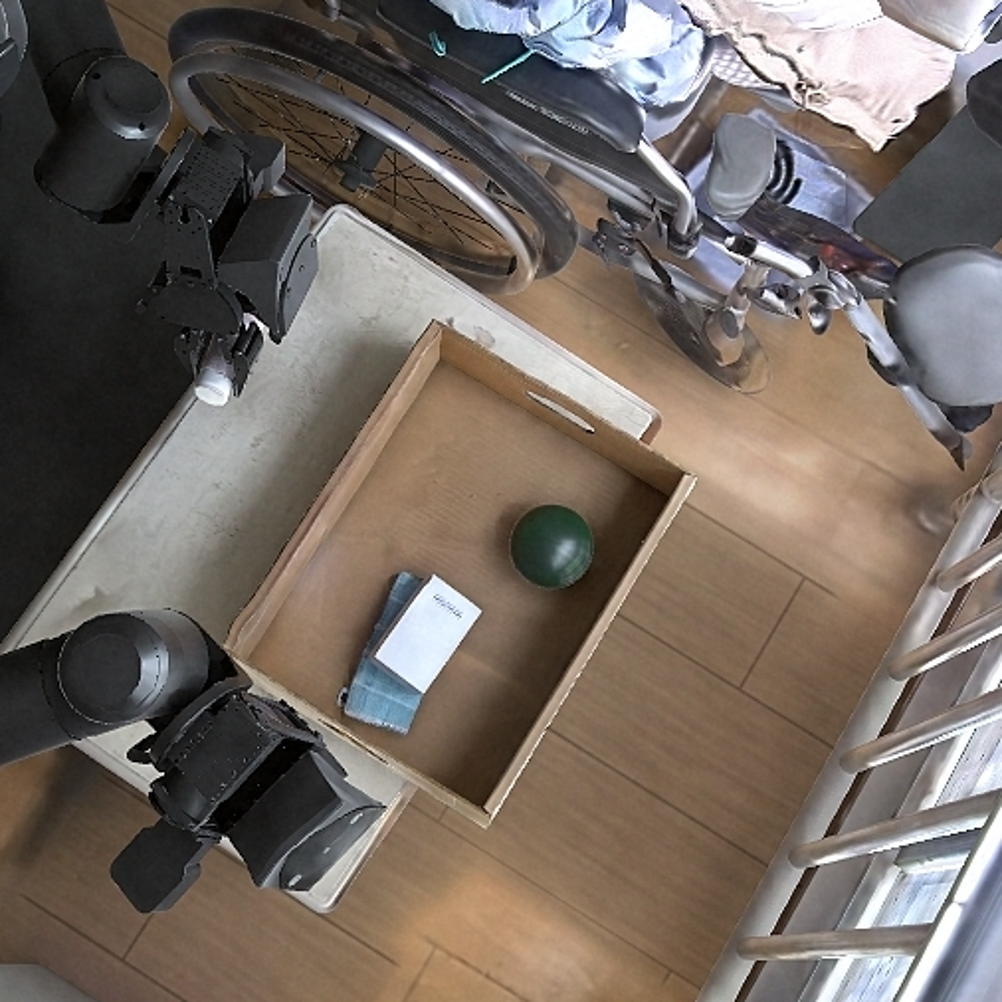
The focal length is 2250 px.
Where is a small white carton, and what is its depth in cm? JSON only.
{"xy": [448, 620], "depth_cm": 198.4}
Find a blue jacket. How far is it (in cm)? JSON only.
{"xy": [616, 28], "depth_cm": 197.8}
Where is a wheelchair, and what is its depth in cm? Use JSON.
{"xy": [945, 361], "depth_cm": 232.1}
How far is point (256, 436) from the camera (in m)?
2.065
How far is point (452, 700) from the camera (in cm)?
200.8
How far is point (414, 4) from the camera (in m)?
2.029
